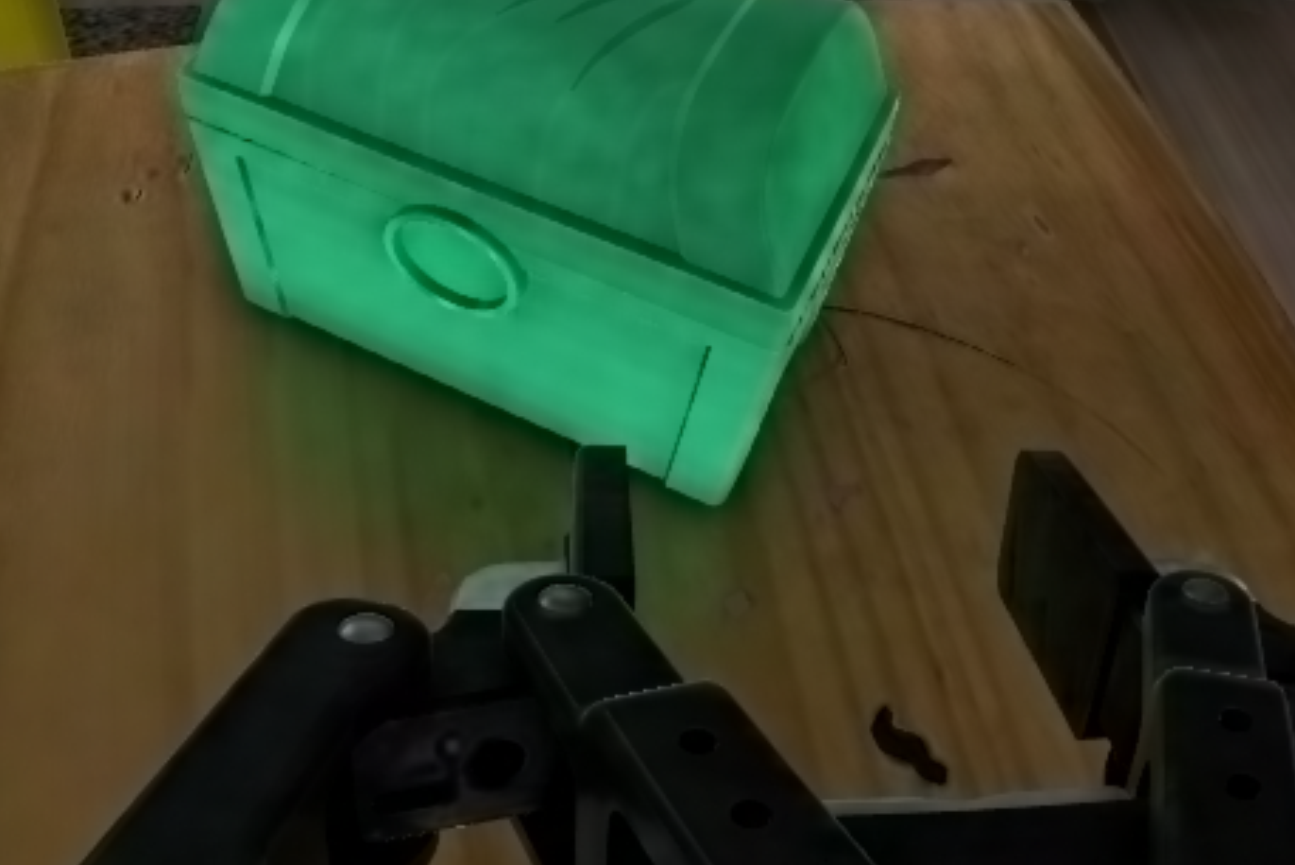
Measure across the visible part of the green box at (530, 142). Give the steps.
True size ~ 13.1 cm
Endpoints: (218, 3), (832, 276)
Size in pixels = sqrt((832 - 218)**2 + (276 - 3)**2) = 672 px
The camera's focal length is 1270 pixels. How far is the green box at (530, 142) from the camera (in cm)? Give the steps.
Distance = focal length * true size / size in pixels = 1270 * 13.1 / 672 = 24.8 cm
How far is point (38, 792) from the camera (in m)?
0.227
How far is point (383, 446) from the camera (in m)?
0.285
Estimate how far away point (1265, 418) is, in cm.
30.4
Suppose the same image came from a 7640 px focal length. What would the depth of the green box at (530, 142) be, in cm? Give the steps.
Distance = focal length * true size / size in pixels = 7640 * 13.1 / 672 = 148.9 cm
